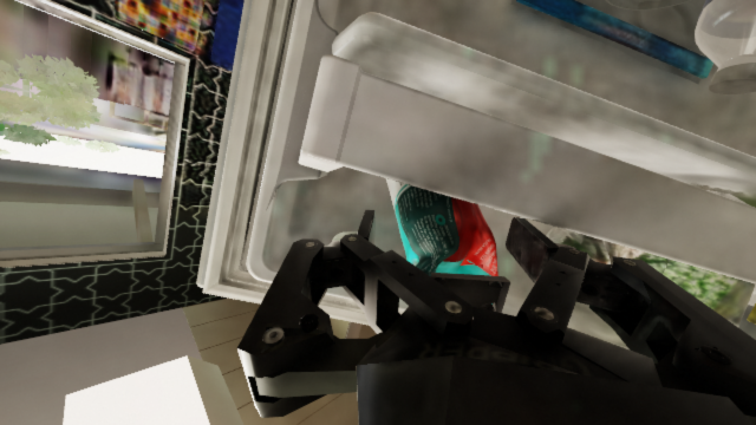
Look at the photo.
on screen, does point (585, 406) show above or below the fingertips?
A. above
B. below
B
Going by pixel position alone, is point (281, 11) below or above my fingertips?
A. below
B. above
B
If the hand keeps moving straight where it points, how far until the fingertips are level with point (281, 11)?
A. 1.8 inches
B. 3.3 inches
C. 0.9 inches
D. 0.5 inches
B
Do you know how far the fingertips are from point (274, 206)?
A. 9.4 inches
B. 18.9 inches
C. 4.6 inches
C
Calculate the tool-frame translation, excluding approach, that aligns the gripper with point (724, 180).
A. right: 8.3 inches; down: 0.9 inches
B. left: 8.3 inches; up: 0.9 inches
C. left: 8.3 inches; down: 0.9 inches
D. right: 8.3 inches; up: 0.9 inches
D
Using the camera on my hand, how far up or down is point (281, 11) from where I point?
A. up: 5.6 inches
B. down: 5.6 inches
A
